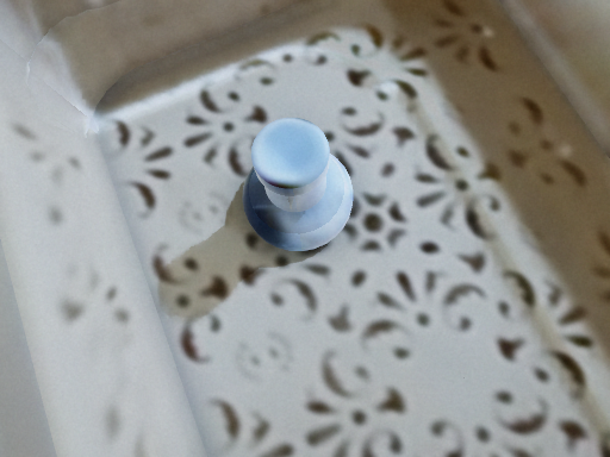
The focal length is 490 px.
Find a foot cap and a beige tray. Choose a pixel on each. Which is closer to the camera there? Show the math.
Foot cap: at (303, 176), depth ≈ 11.9 cm
Beige tray: at (137, 30), depth ≈ 15.4 cm
Compare the depths: 11.9 < 15.4
Answer: foot cap
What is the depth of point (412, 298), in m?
0.143
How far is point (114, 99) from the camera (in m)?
0.167
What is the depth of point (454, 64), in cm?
16.5
